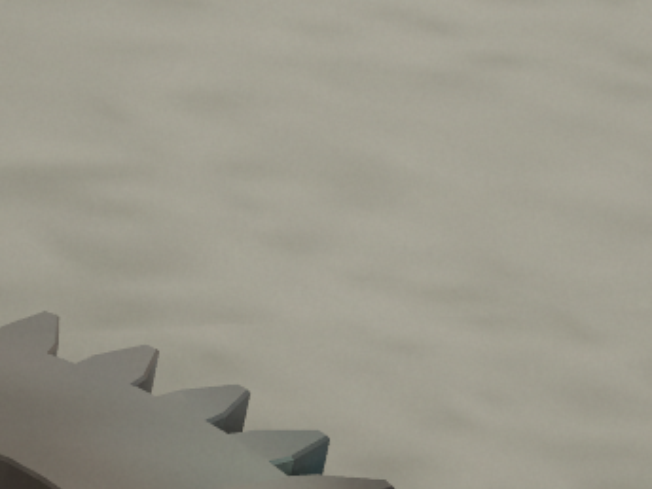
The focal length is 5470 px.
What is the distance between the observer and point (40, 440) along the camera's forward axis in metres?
0.57

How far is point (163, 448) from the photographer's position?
1.893ft

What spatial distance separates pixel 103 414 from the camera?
0.58 metres

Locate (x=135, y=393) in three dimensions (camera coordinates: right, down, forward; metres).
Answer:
(-0.020, 0.016, 0.589)

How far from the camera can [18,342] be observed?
596mm

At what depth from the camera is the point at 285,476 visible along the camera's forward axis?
1.889ft

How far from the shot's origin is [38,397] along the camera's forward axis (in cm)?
58.4

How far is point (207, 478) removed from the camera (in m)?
0.57

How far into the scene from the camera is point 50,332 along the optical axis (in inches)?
23.64

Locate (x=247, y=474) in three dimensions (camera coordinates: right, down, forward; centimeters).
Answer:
(-0.8, 2.4, 57.4)

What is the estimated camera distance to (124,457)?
57.3 centimetres

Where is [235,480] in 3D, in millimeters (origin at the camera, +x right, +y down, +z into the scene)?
(-9, 25, 573)
